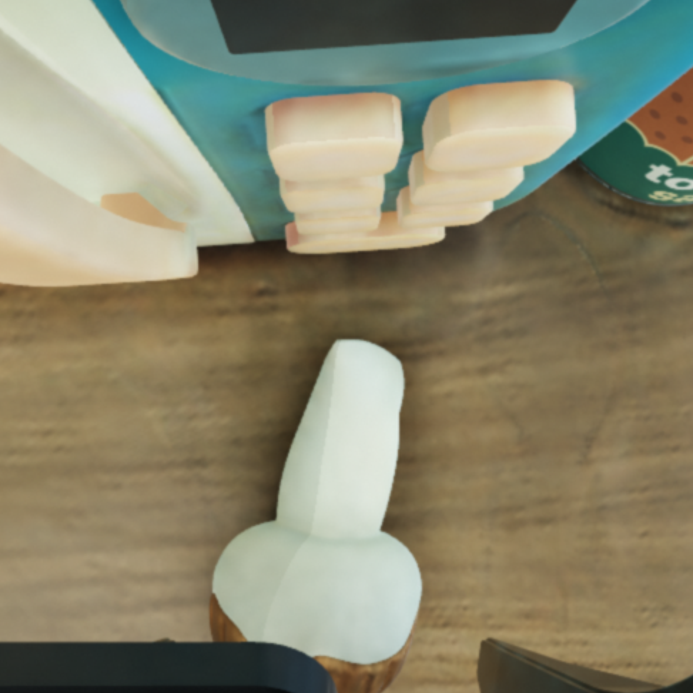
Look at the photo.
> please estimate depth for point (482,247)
~18.0 cm.
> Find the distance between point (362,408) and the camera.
~15.2 cm.
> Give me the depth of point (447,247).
~17.9 cm.
